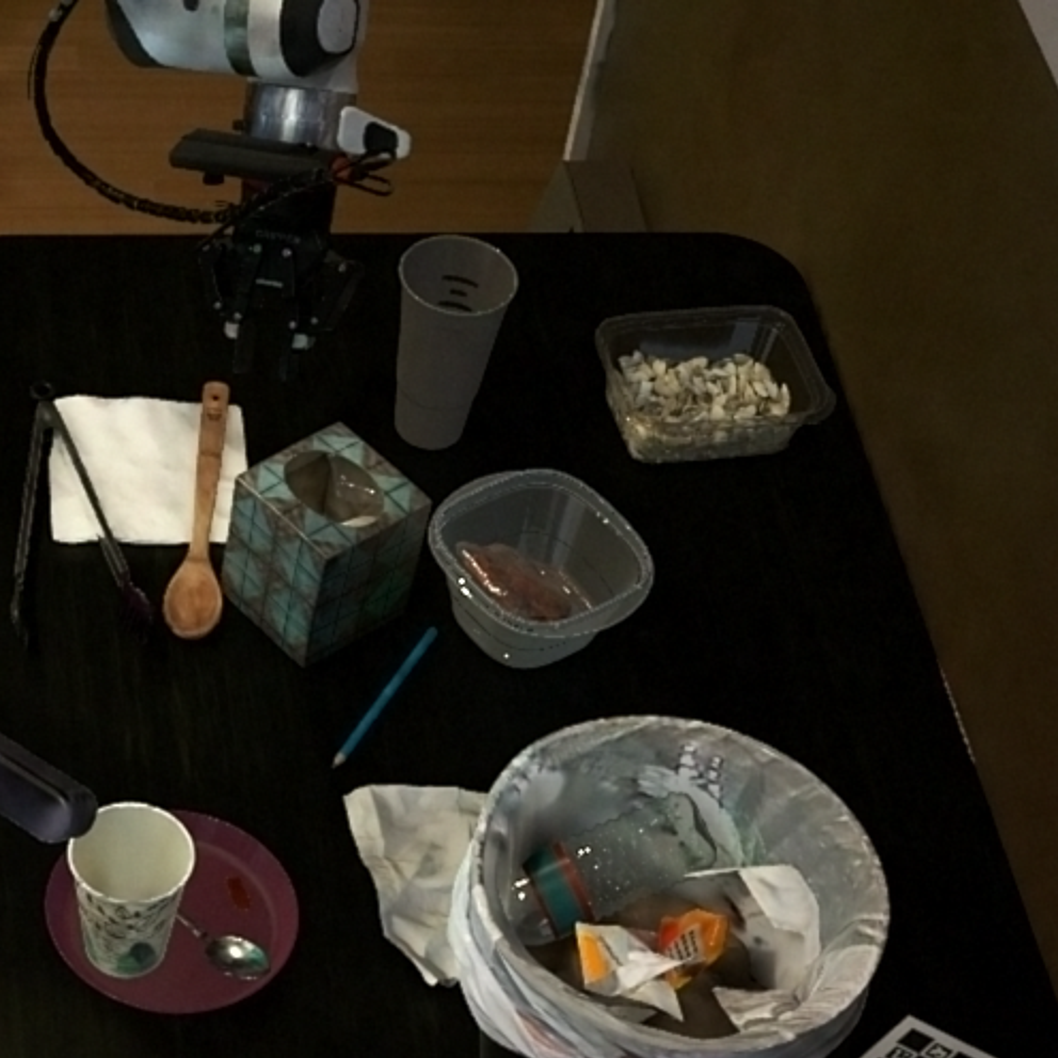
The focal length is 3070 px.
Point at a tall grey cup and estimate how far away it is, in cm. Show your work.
Position in the image: (434, 335)
Edge pixels: (398, 433), (472, 239)
Apparent size = sqrt((472 - 398)^2 + (433 - 239)^2) = 208 px
Real size: about 18.0 cm
Distance = focal length * real size / apparent size = 3070 * 18.0 / 208 = 265.7 cm
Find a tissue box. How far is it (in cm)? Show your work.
Position in the image: (350, 587)
Edge pixels: (251, 618), (393, 467)
Apparent size = sqrt((393 - 251)^2 + (618 - 467)^2) = 207 px
Real size: about 17.0 cm
Distance = focal length * real size / apparent size = 3070 * 17.0 / 207 = 252.1 cm
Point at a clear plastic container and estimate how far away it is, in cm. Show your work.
Position in the image: (628, 576)
Edge pixels: (479, 480), (590, 639)
Apparent size = sqrt((590 - 479)^2 + (639 - 480)^2) = 194 px
Real size: about 15.9 cm
Distance = focal length * real size / apparent size = 3070 * 15.9 / 194 = 251.6 cm
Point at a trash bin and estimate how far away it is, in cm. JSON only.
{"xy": [551, 1048], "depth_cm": 193.4}
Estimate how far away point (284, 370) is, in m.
2.45
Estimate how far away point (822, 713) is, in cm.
246.7
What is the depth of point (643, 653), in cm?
249.8
